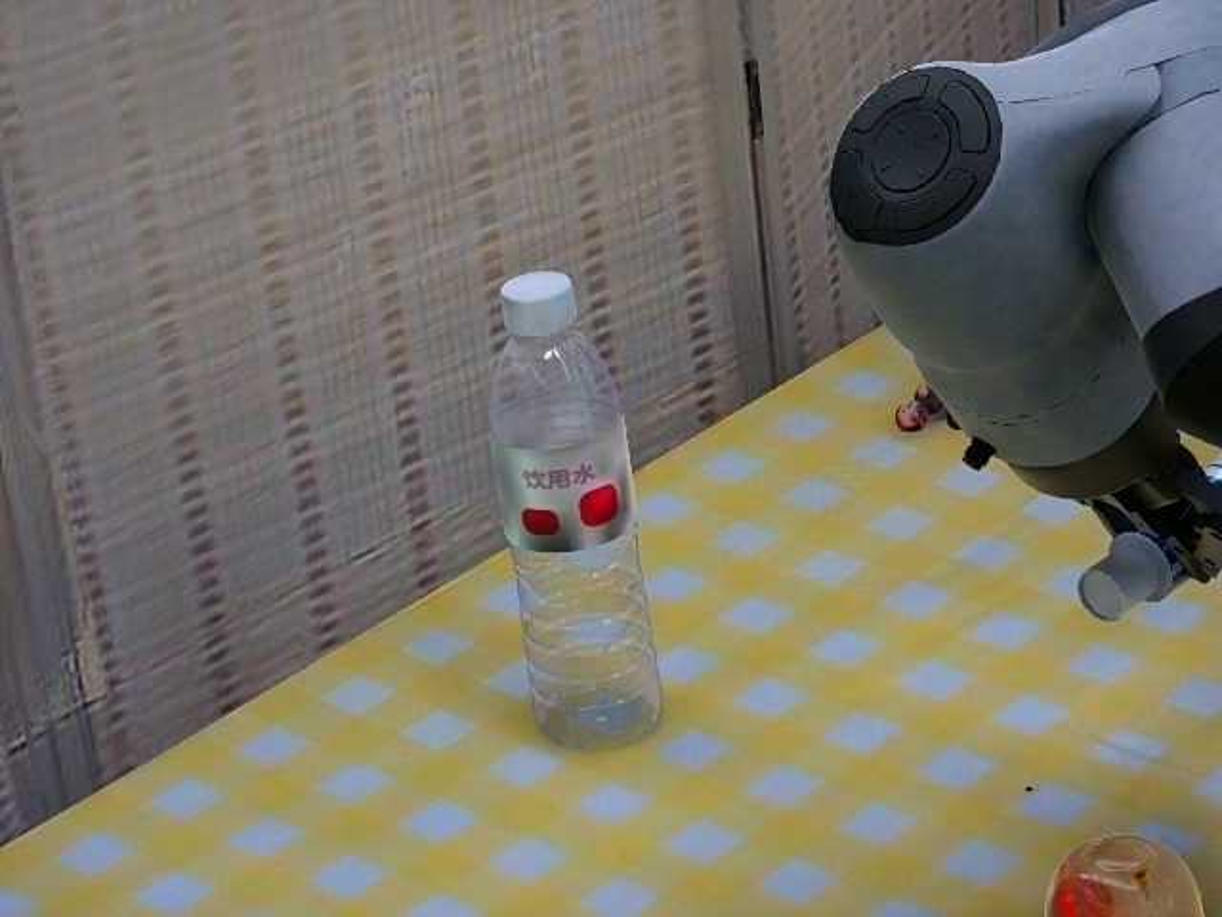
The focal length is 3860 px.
the clear plastic bottle located at (585, 679) est. width:
0.2 feet
sensor-to-clear plastic bottle located at (585, 679) distance:
5.8 feet
